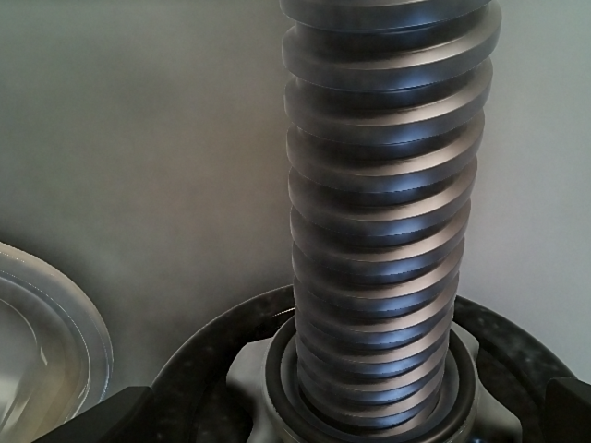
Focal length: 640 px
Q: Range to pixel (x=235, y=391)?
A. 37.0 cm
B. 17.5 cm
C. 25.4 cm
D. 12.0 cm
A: D
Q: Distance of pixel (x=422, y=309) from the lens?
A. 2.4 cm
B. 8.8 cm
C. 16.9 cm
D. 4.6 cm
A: B
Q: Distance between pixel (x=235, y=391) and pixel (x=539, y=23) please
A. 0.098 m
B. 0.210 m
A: A
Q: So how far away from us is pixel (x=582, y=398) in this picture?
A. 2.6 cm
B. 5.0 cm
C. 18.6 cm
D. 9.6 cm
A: D
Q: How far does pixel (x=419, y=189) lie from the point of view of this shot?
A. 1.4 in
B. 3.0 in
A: B
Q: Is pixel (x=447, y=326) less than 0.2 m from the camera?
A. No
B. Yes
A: B
